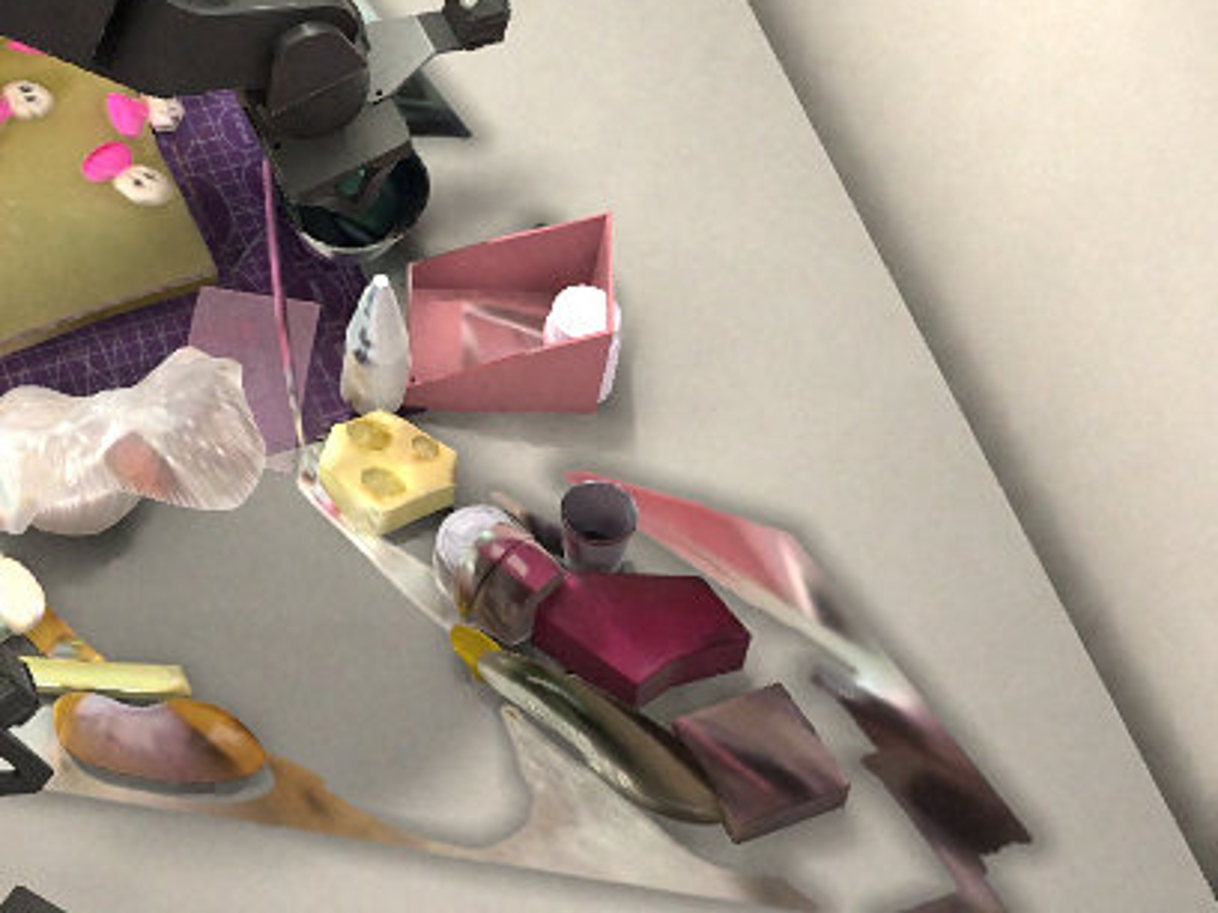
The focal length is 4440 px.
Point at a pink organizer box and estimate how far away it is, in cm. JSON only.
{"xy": [467, 350], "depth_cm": 224.9}
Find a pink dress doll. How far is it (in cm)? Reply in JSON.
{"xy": [126, 183], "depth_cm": 228.2}
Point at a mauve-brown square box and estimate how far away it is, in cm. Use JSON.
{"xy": [762, 768], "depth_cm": 208.5}
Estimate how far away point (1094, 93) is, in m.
2.08
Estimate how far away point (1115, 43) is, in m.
2.04
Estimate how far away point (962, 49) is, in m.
2.21
